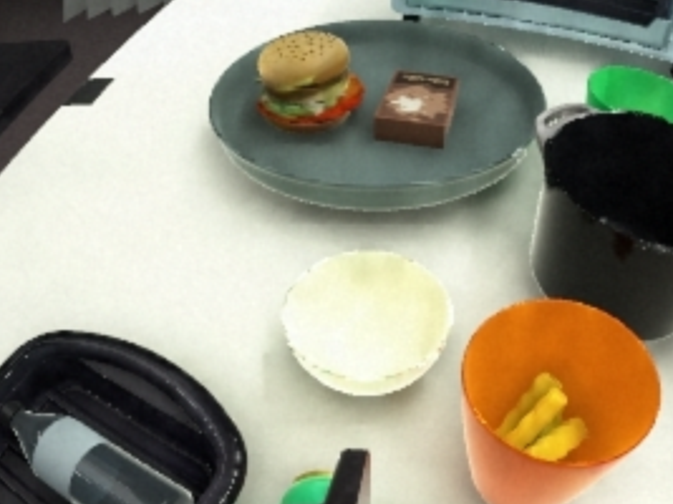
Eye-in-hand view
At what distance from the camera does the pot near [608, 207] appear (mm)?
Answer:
388
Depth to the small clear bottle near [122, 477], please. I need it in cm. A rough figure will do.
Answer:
25
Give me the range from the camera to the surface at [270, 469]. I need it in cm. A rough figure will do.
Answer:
29
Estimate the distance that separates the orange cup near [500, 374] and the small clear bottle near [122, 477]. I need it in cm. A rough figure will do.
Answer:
17
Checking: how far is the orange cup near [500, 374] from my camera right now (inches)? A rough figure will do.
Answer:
11
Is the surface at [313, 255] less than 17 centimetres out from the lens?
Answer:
no
